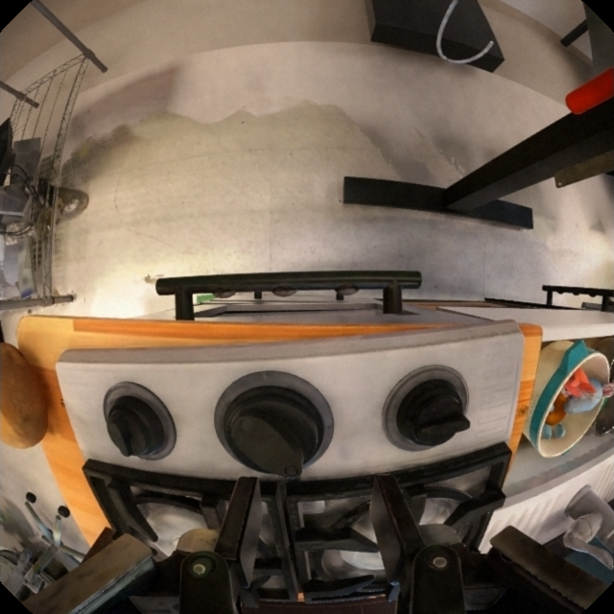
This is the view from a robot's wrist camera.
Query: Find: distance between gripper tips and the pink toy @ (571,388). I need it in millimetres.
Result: 266 millimeters
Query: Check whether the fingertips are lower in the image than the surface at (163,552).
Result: no
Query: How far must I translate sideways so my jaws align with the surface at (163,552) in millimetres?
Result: left 114 millimeters
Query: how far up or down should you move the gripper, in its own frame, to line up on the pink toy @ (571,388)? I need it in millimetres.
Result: down 17 millimeters
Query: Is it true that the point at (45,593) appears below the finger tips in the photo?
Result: yes
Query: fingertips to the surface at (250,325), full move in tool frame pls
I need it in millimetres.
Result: left 33 millimeters / up 54 millimeters / forward 58 millimeters
